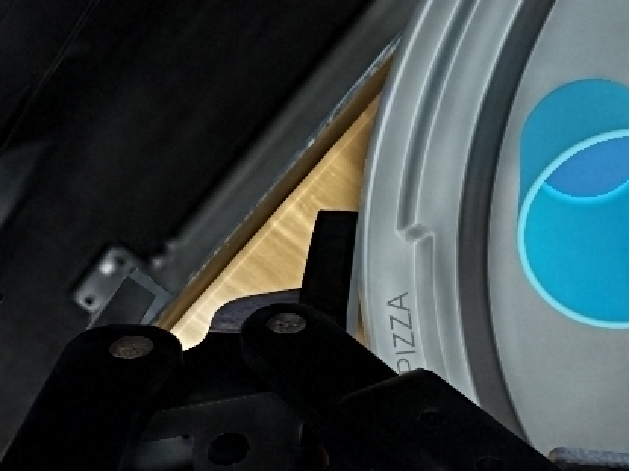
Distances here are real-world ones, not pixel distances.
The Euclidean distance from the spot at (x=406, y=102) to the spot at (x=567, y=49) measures 4.0 centimeters.
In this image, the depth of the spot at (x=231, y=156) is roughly 103.2 centimeters.
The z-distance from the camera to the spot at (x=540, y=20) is 20.6 centimeters.
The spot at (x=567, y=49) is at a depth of 20.9 centimeters.
